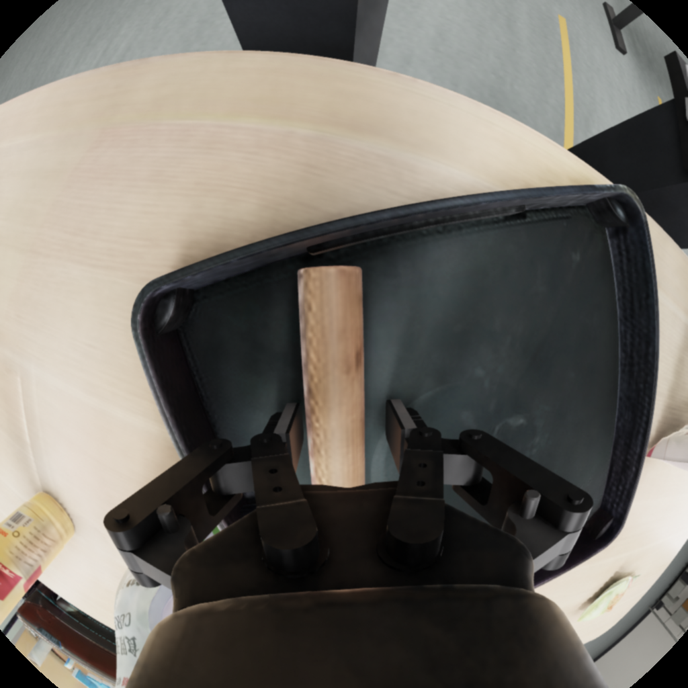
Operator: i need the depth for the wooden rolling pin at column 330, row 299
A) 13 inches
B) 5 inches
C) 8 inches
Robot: B)
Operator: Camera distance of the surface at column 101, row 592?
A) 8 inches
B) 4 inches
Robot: A)
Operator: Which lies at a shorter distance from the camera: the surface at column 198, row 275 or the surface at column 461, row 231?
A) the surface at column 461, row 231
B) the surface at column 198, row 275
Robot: B)
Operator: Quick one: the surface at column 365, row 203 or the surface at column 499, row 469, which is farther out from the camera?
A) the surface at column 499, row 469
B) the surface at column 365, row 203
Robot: B)
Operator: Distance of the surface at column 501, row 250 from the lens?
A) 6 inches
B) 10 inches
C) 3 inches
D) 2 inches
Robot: A)
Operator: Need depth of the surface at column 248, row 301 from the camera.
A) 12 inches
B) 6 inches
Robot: B)
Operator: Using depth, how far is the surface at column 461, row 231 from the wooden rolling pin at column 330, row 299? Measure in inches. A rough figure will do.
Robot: 3 inches.
